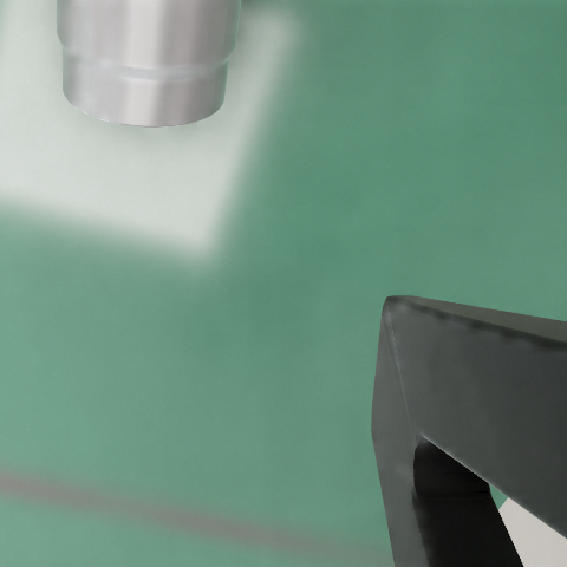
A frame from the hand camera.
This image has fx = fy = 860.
In a straight line, how far is point [391, 191] from the fingertips? [cm]
Approximately 8.8 cm.
How far away along the pointing direction is point [41, 111] from the gripper fingertips? [cm]
7.6 cm.
how much do we translate the arm in the plane normal to the approach direction to target point [41, 111]
[cm]
The move is 2.0 cm left and 0.6 cm up.
